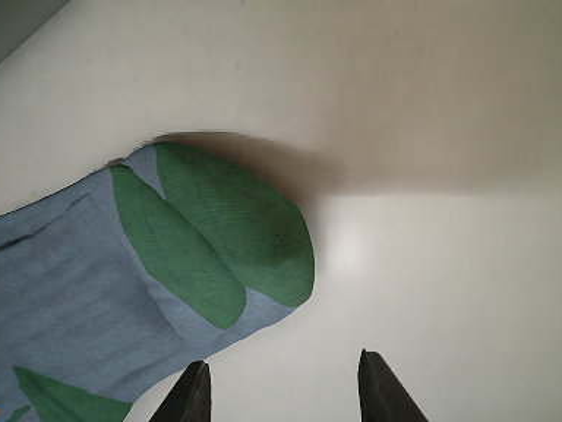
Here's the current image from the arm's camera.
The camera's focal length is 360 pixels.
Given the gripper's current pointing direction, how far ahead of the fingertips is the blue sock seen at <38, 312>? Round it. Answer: 0.06 metres along the approach axis.
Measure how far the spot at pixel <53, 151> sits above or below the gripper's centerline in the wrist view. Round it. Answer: 0.04 metres up in the tool frame.
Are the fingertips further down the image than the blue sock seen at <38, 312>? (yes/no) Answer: Yes.
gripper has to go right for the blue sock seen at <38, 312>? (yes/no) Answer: no
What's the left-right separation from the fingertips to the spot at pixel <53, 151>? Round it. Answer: Best guess: 0.09 metres left.
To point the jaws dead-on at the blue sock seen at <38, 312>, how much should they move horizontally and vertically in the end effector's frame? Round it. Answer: It's 0.11 metres left and 0.03 metres down.
